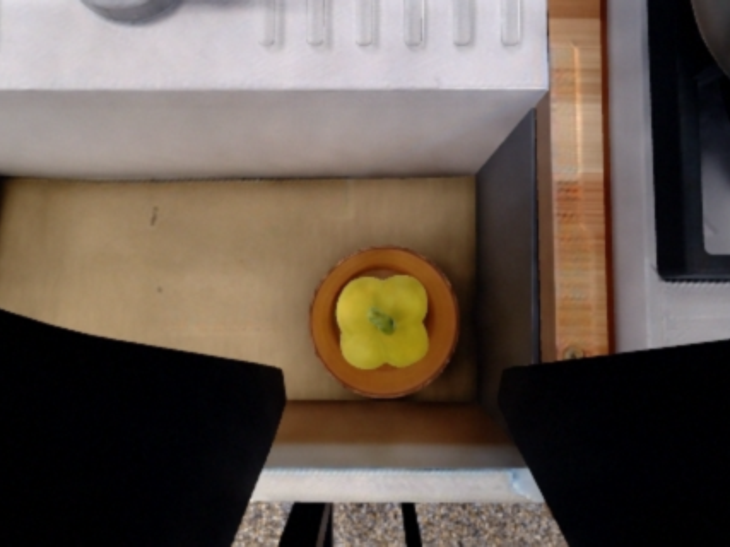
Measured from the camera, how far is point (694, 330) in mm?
105

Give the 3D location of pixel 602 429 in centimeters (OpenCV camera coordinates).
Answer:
(3.7, 2.4, 5.0)

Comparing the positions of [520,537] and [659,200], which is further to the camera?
[520,537]

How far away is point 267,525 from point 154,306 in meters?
0.619

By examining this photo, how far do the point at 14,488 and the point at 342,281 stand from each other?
18.1 cm

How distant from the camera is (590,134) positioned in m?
0.121

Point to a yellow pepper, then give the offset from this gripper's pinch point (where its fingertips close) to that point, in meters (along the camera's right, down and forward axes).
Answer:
(388, 337), offset (0.003, -0.002, 0.055)

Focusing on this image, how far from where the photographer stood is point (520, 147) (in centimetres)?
14.6

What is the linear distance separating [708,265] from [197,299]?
0.801 feet

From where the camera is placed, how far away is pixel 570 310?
0.118 m

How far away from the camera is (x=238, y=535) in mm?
633

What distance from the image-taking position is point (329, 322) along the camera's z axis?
0.206 metres

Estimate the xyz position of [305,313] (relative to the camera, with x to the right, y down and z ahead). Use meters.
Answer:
(-0.038, 0.026, 0.214)

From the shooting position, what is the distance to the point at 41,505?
28mm

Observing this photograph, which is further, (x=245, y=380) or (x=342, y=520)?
(x=342, y=520)

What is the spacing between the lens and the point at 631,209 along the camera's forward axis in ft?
0.361

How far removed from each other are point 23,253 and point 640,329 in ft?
1.111

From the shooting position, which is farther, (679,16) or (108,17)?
(108,17)
